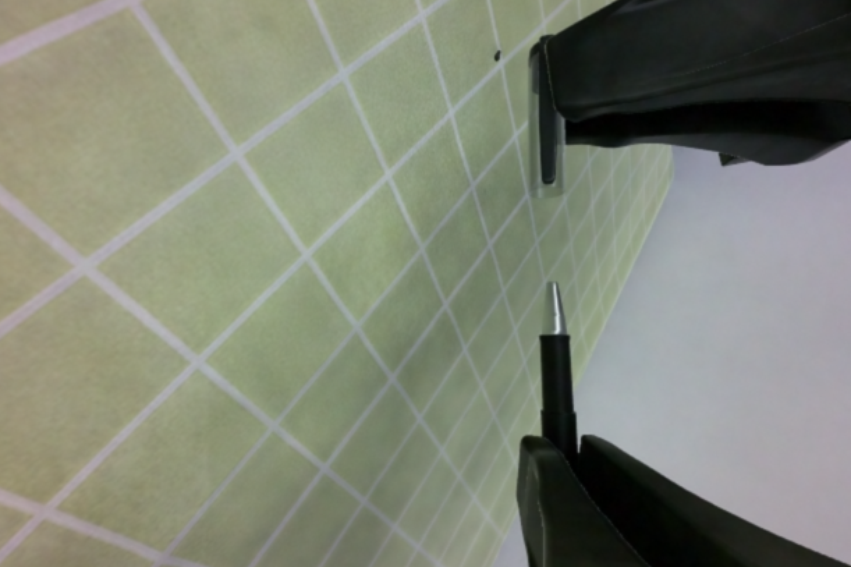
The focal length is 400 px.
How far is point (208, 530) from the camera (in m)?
0.133
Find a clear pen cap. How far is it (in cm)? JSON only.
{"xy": [553, 184], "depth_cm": 10.7}
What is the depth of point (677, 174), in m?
0.563
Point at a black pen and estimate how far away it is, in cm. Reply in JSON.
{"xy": [557, 421], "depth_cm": 10.9}
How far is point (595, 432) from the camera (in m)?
0.378
